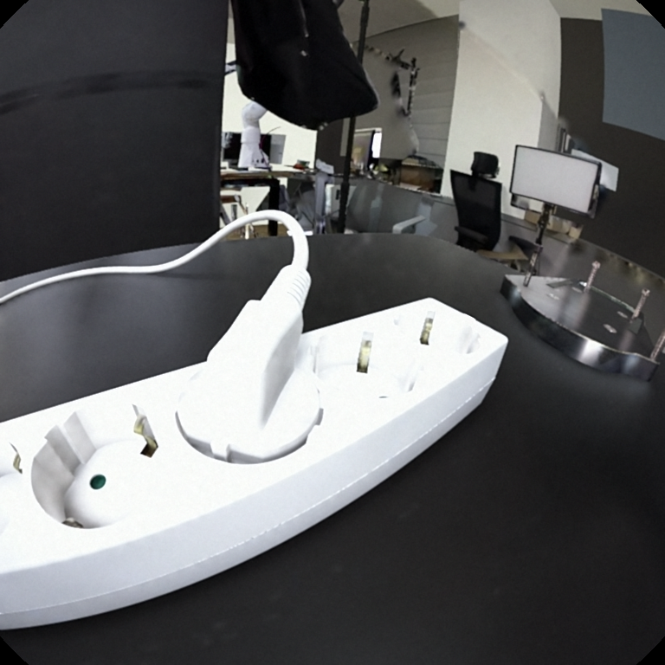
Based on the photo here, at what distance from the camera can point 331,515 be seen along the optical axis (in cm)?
8.9

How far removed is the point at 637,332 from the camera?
211 millimetres

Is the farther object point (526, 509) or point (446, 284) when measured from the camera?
point (446, 284)

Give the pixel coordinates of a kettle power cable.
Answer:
[296,230]

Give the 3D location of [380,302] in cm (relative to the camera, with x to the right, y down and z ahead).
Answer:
(3.8, -2.4, 24.3)

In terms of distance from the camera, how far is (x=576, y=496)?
9.1cm

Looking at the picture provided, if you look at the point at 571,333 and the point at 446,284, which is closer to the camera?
the point at 571,333

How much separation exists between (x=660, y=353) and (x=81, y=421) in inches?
19.34

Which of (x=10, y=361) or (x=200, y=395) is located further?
(x=10, y=361)

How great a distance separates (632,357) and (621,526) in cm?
16.9

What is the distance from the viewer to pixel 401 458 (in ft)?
0.322

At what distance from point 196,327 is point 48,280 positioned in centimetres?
21.8

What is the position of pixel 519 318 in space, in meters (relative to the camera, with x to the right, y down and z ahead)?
(0.167, -0.013, 0.242)

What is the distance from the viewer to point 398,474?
0.106 m

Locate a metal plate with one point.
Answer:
(607,341)

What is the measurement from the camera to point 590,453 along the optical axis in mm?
111

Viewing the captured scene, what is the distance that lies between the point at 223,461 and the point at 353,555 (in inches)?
2.07

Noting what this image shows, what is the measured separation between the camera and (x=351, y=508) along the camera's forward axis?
0.092 m

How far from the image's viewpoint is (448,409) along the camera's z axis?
10.5cm
